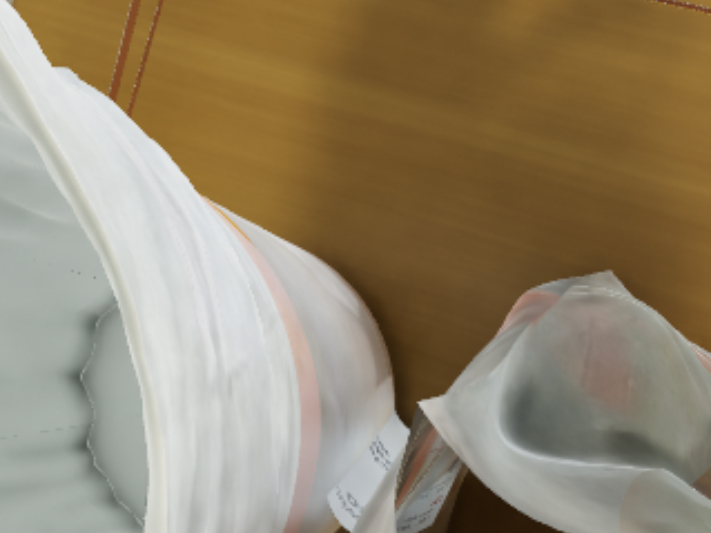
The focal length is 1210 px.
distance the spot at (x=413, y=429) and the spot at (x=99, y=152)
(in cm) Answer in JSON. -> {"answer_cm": 9.0}
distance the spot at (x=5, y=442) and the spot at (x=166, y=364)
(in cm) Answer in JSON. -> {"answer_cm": 31.1}
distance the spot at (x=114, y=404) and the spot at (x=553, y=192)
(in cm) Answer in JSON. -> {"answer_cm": 23.2}
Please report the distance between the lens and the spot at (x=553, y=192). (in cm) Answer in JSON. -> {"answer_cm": 54.9}
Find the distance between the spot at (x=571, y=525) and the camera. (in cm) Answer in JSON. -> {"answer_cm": 26.7}
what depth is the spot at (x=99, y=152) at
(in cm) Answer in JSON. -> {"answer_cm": 25.8}
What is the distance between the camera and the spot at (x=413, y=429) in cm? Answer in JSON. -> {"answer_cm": 26.5}
